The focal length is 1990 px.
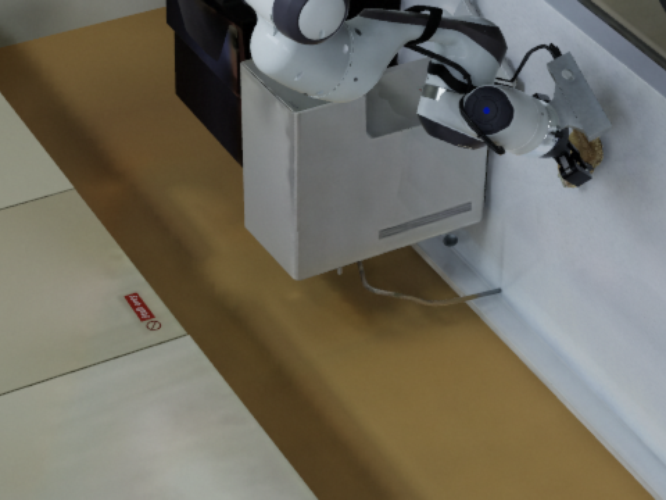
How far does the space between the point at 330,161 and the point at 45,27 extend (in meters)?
1.175

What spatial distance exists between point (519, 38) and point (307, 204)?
431 mm

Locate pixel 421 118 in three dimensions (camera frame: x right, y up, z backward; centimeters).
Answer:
(12.7, 18.8, -286.4)

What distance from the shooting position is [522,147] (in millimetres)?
2858

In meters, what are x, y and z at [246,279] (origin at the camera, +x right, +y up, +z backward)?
(-0.153, -0.053, -3.521)

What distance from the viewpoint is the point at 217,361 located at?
3341 millimetres

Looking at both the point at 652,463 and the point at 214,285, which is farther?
the point at 214,285

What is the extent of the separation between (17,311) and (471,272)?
0.928 m

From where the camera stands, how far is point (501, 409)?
3.271m

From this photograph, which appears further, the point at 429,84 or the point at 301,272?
the point at 301,272

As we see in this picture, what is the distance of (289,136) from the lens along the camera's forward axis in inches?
122.91

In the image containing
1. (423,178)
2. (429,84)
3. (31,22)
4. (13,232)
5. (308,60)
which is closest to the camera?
(308,60)

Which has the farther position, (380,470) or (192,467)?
(380,470)

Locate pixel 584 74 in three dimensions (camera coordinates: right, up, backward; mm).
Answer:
(385, 268, -3045)

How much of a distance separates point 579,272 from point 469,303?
308 millimetres

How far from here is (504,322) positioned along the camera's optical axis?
11.236 ft

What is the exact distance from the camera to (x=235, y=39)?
335.2 centimetres

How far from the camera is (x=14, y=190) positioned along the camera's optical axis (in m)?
3.182

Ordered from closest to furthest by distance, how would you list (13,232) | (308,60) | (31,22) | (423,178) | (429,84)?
(308,60) < (429,84) < (13,232) < (423,178) < (31,22)

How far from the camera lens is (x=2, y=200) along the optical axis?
10.368 ft

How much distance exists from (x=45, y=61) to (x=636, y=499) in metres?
1.628

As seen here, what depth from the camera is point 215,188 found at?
3739mm

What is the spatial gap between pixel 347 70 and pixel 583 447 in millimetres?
862
